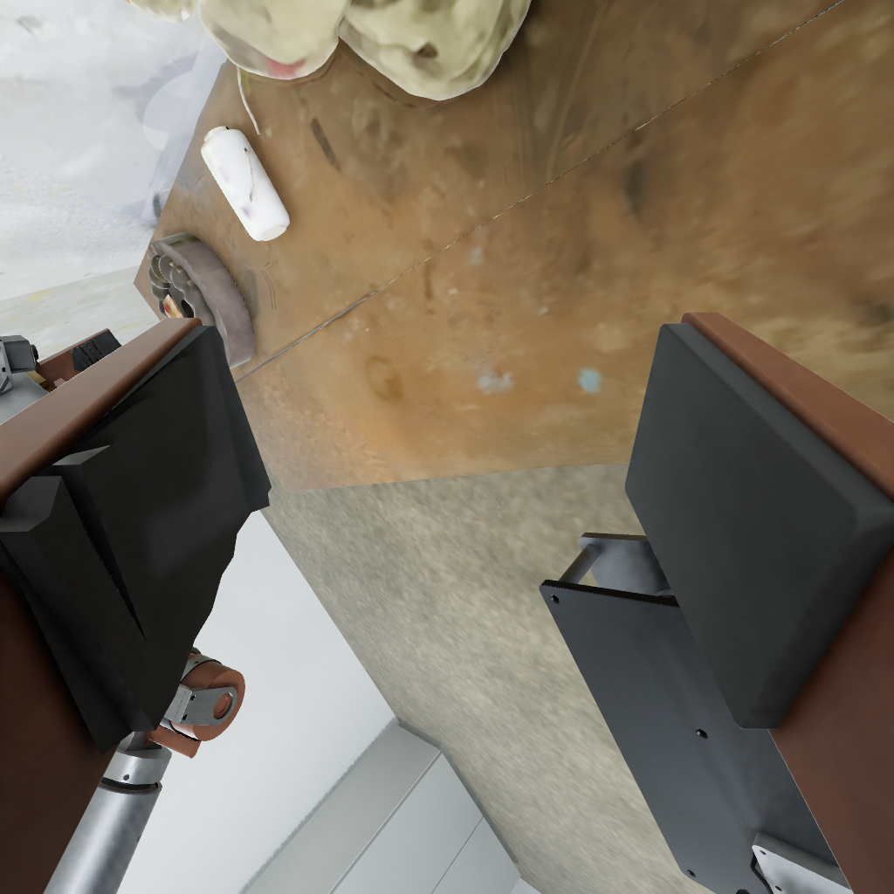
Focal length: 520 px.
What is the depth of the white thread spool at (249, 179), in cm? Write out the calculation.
True size: about 3.4 cm
Edges: (224, 194), (265, 171)
Apparent size = sqrt((265 - 224)^2 + (194 - 171)^2) = 47 px
Distance from the camera = focal length * true size / apparent size = 520 * 3.4 / 47 = 37.6 cm
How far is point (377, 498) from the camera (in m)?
1.64
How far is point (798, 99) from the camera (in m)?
0.17
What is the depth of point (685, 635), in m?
0.48
